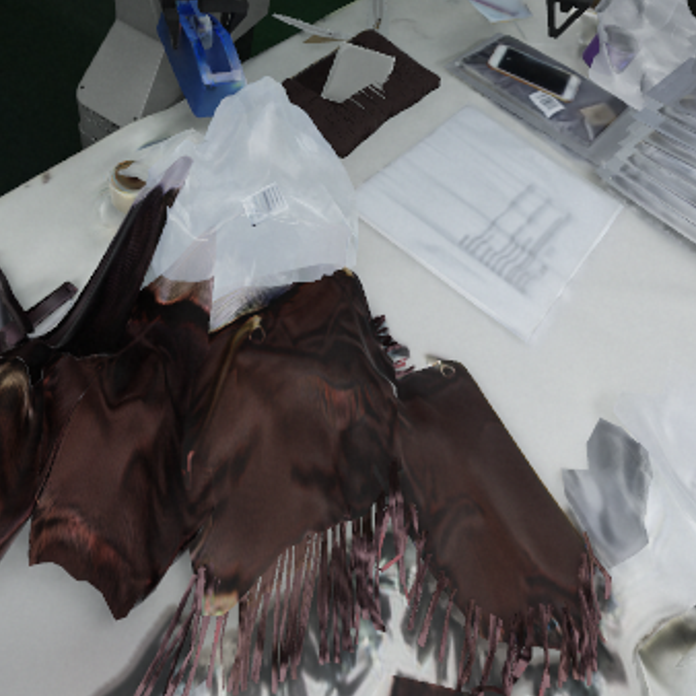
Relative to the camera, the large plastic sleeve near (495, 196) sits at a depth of 956 mm.
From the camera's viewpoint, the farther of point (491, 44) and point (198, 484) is point (491, 44).
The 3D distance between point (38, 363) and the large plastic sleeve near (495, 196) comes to 732 mm.
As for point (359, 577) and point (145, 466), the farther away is point (359, 577).
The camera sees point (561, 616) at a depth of 694 mm.
